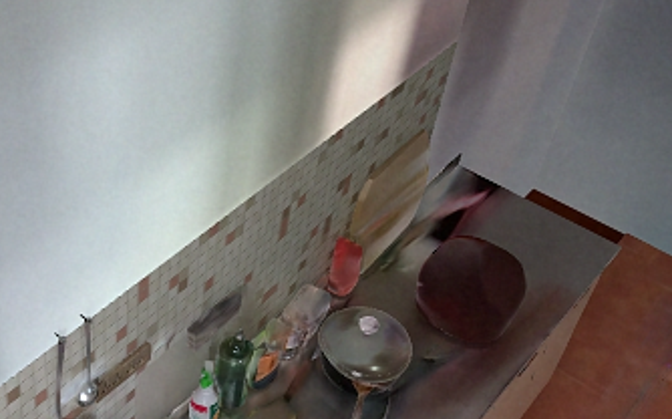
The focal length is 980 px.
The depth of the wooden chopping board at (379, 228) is two hundred ninety-eight centimetres.
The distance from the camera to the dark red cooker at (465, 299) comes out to two hundred seventy-eight centimetres.
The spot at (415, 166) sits three hundred six centimetres from the camera.
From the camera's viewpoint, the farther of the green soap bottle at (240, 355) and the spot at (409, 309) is the spot at (409, 309).
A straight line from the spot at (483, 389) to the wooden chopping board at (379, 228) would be fifty-seven centimetres long.
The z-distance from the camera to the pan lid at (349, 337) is two hundred sixty-three centimetres.
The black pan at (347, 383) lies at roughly two hundred sixty-one centimetres from the camera.
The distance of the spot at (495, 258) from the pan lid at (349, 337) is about fifty-three centimetres.
